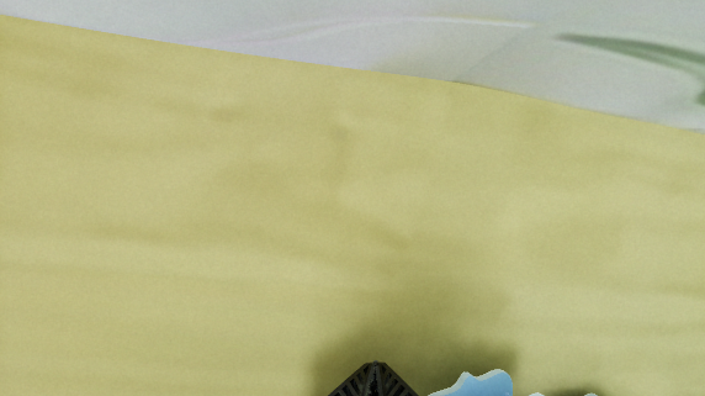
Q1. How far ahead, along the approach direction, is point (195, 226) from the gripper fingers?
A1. Approx. 0.032 m

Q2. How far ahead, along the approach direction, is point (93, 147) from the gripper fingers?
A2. Approx. 0.039 m

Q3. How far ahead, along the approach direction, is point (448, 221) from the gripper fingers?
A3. Approx. 0.048 m

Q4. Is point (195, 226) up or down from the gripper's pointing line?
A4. Up

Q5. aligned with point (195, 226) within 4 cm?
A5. No

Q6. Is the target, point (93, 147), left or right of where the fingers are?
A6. Left

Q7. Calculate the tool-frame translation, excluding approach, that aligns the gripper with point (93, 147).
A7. Left: 0.095 m, up: 0.064 m

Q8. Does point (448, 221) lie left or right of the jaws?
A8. Right

